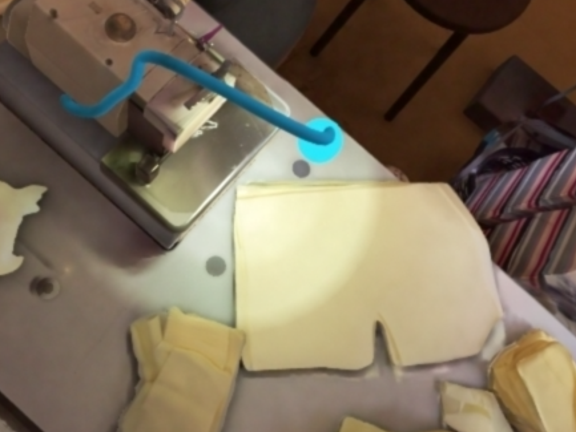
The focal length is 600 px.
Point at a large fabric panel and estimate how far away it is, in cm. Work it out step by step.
Position in the image: (434, 281)
Endpoints: (366, 183), (371, 362)
Size in pixels = √((371 − 366)² + (362 − 183)²) = 179 px
Physical size ≈ 23.7 cm
Depth = focal length × physical size / size in pixels = 600 × 23.7 / 179 = 79.4 cm
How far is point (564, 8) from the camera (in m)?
1.965
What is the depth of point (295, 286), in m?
0.765
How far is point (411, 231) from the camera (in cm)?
82.4
